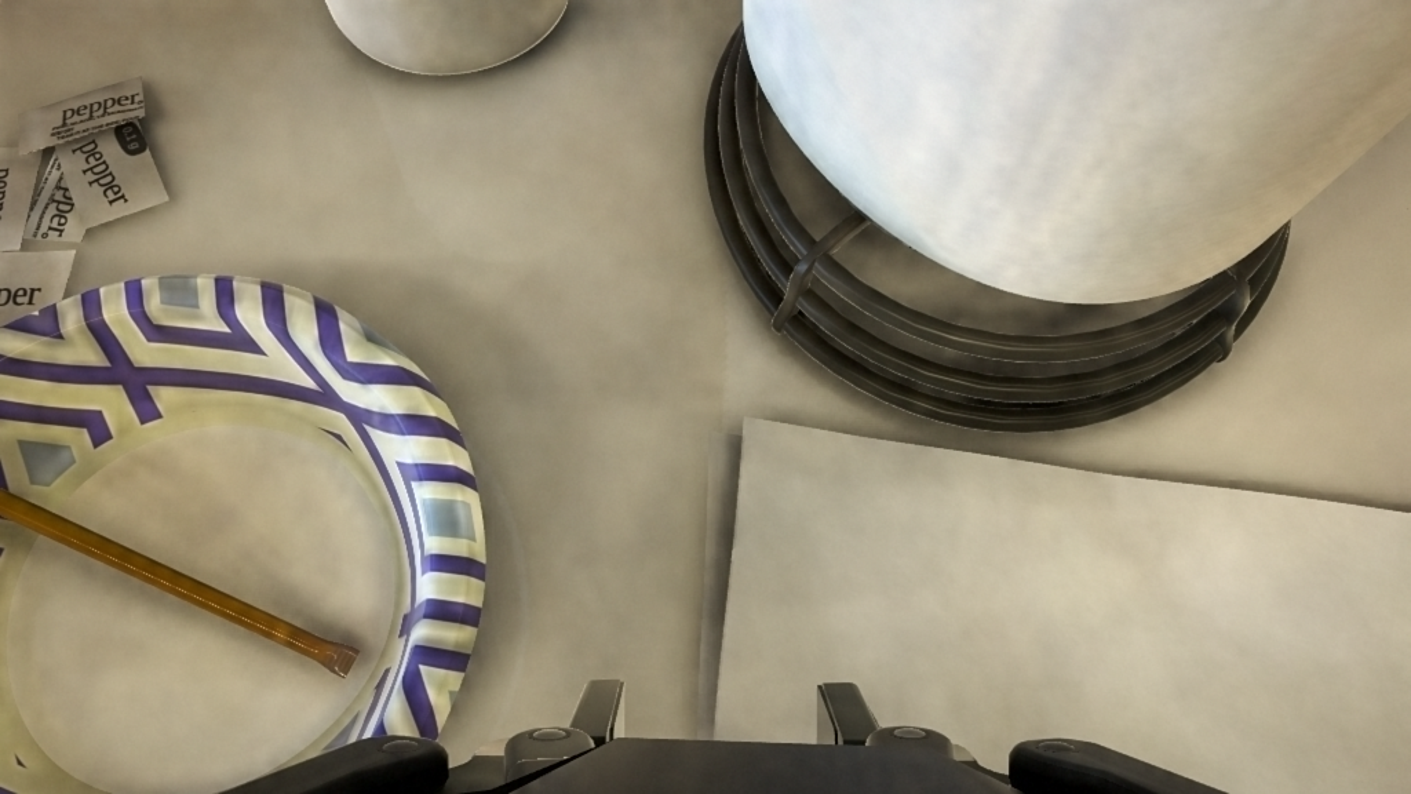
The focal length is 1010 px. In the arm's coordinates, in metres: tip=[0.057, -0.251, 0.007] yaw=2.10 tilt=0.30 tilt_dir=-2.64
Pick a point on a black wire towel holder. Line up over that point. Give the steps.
Black wire towel holder: pixel (1221, 299)
Spot straight below the gripper: (720, 744)
Gap right in the image ≈ 0.125 m
Gap up in the image ≈ 0.104 m
Image right, in the arm's axes = (cos(yaw), sin(yaw)) = (cos(2.10), sin(2.10)) = (-0.505, 0.863)
Image up, in the arm's axes = (-sin(yaw), cos(yaw)) = (-0.863, -0.505)
Move = gap right · image right + gap up · image up = 0.125 · (-0.505, 0.863) + 0.104 · (-0.863, -0.505) = (-0.153, 0.055) m
Goal = tip + move = (0.057, -0.251) + (-0.153, 0.055) = (-0.096, -0.196) m
Length of the move = √((-0.153)² + 0.055²) = 0.163 m
Lined up already (within 0.02 m)? 0.163 ≥ 0.02, so no
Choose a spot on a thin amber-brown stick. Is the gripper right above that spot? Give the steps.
Thin amber-brown stick: pixel (135, 564)
Spot straight below the gripper: (720, 744)
Gap right in the image ≈ -0.135 m
Gap up in the image ≈ 0.038 m
Image right, in the arm's axes = (cos(yaw), sin(yaw)) = (cos(2.10), sin(2.10)) = (-0.505, 0.863)
Image up, in the arm's axes = (-sin(yaw), cos(yaw)) = (-0.863, -0.505)
Move = gap right · image right + gap up · image up = -0.135 · (-0.505, 0.863) + 0.038 · (-0.863, -0.505) = (0.035, -0.136) m
Goal = tip + move = (0.057, -0.251) + (0.035, -0.136) = (0.092, -0.387) m
Length of the move = √(0.035² + (-0.136)²) = 0.140 m
Lined up (within 0.02 m)? 0.140 ≥ 0.02, so no
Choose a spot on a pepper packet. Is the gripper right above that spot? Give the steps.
Pepper packet: pixel (51, 119)
Spot straight below the gripper: (720, 744)
Gap right in the image ≈ -0.196 m
Gap up in the image ≈ 0.174 m
Image right, in the arm's axes = (cos(yaw), sin(yaw)) = (cos(2.10), sin(2.10)) = (-0.505, 0.863)
Image up, in the arm's axes = (-sin(yaw), cos(yaw)) = (-0.863, -0.505)
Move = gap right · image right + gap up · image up = -0.196 · (-0.505, 0.863) + 0.174 · (-0.863, -0.505) = (-0.051, -0.257) m
Goal = tip + move = (0.057, -0.251) + (-0.051, -0.257) = (0.006, -0.508) m
Length of the move = √((-0.051)² + (-0.257)²) = 0.262 m
Lined up (within 0.02 m)? 0.262 ≥ 0.02, so no
